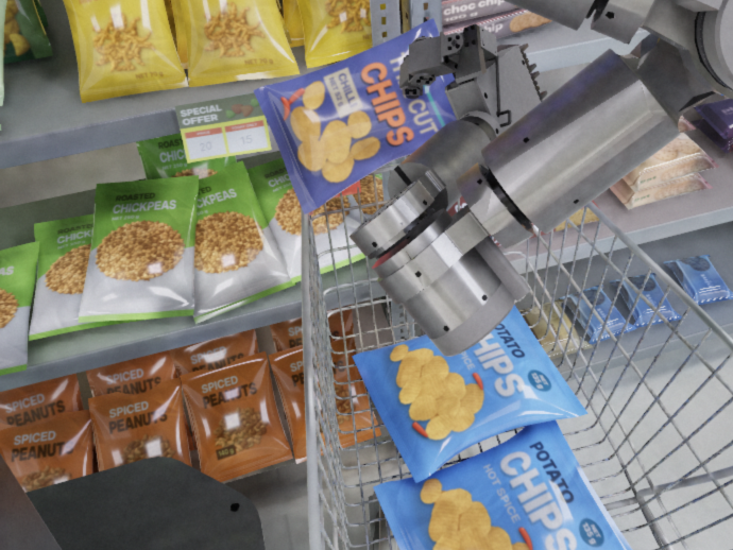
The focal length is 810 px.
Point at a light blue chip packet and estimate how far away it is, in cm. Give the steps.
Location: (441, 426)
Edge pixels: (382, 420), (547, 353)
Span in pixels = √((547 − 382)² + (420 − 353)²) = 178 px
Physical span ≈ 23.0 cm
Depth = focal length × physical span / span in pixels = 810 × 23.0 / 178 = 104.7 cm
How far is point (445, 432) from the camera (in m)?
0.953
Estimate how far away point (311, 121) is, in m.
0.823
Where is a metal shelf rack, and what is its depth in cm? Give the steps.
Location: (229, 116)
Edge pixels: (218, 98), (227, 155)
Span in pixels = √((227 − 218)² + (155 − 98)²) = 58 px
Physical span ≈ 7.4 cm
Depth = focal length × physical span / span in pixels = 810 × 7.4 / 58 = 103.3 cm
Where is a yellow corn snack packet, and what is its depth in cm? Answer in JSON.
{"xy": [227, 41], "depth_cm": 97.9}
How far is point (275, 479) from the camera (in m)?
1.525
